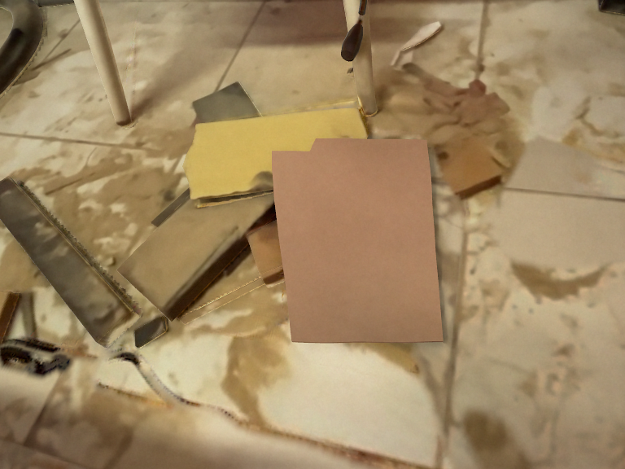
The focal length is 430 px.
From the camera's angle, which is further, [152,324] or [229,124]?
[229,124]

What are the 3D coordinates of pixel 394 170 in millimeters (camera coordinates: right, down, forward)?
(108, -85, 571)

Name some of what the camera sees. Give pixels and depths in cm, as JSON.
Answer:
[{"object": "grey-brown bar", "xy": [44, 251], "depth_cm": 61.4}]

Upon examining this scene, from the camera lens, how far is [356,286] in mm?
482

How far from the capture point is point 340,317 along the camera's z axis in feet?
1.514

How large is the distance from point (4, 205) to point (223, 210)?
380 millimetres

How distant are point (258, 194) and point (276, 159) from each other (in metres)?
0.060

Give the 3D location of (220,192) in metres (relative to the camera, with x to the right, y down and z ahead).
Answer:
(-0.122, -0.056, 0.575)

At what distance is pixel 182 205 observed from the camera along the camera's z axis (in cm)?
59.8

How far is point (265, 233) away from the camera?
21.65 inches

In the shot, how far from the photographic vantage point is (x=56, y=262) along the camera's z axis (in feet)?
1.966

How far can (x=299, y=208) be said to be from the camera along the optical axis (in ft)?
1.716

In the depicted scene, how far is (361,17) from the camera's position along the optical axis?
0.563 metres

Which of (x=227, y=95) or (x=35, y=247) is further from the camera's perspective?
(x=227, y=95)

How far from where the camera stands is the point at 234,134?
0.653 metres

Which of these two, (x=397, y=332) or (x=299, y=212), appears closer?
(x=397, y=332)

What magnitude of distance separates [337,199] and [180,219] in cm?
21.7

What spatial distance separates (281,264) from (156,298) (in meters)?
0.157
